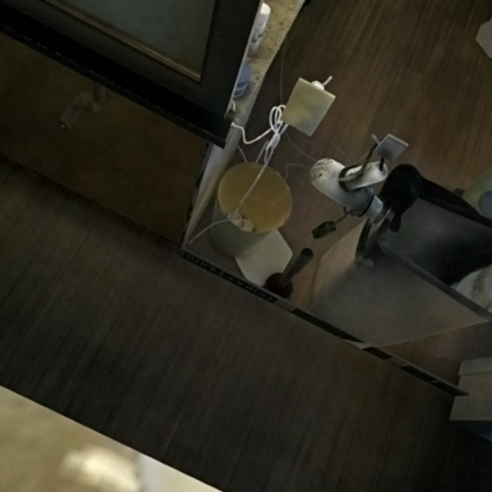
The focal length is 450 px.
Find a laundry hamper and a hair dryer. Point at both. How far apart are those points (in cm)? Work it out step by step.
Laundry hamper: pixel (420, 244), depth ≈ 154.0 cm
Hair dryer: pixel (357, 188), depth ≈ 99.6 cm
Offset across the image ≈ 37.6 cm
Depth offset = 154.0 − 99.6 = 54.4 cm
Distance = √(offset across the image² + depth offset²) = √(37.6² + 54.4²) = 66.1 cm
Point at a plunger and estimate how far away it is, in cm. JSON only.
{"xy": [279, 286], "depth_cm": 176.1}
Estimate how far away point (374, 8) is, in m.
2.373
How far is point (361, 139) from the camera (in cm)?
212.4
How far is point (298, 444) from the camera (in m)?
1.680
